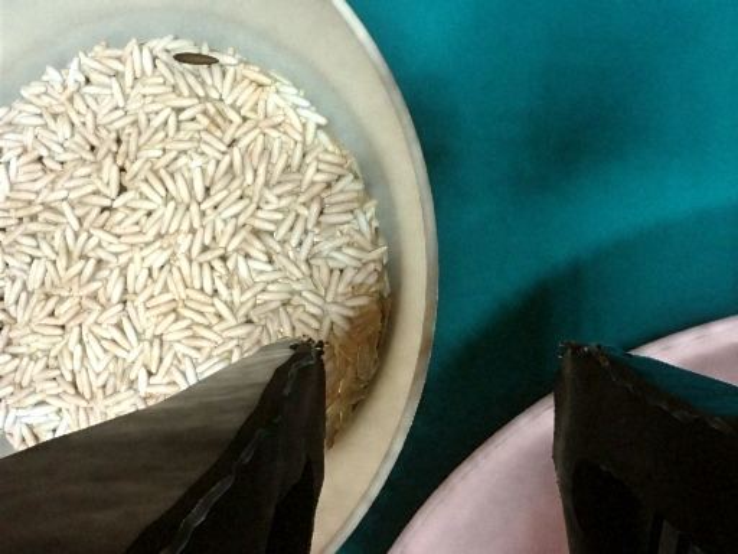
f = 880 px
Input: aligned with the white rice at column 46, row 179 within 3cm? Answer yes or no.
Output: no
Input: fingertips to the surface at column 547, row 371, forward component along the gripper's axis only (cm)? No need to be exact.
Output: 6
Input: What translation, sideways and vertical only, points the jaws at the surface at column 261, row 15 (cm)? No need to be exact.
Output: left: 3, up: 3
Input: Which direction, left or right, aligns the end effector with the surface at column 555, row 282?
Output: right
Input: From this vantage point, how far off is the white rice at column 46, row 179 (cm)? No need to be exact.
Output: 17
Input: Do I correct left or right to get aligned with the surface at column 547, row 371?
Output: right
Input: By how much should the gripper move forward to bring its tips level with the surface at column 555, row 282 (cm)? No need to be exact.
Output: 7
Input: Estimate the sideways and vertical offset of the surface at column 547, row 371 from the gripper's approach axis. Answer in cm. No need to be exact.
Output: right: 3, down: 3
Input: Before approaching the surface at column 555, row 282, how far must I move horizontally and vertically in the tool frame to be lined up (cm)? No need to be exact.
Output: right: 3, down: 2
